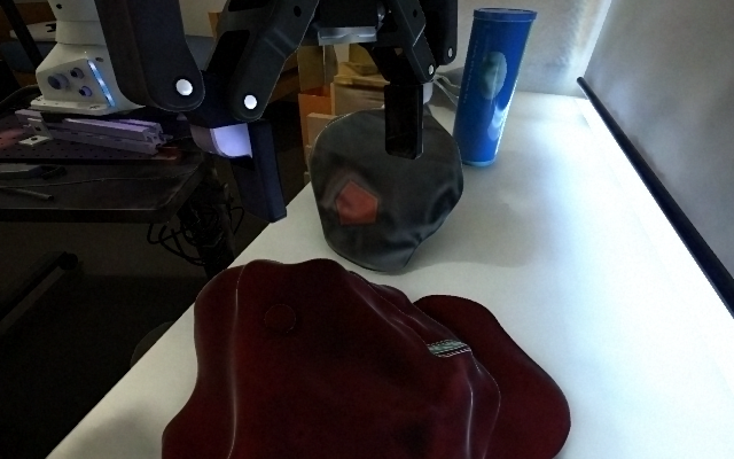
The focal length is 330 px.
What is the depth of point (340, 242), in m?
0.35
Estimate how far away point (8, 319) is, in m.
1.21
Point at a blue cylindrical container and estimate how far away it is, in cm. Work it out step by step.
Location: (486, 52)
Edge pixels: (461, 84), (512, 95)
Size in the image = √((512 − 461)² + (95 − 84)²) = 52 px
Physical size ≈ 7.2 cm
Distance = focal length × physical size ÷ size in the image = 330 × 7.2 ÷ 52 = 45.7 cm
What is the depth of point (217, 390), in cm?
17.4
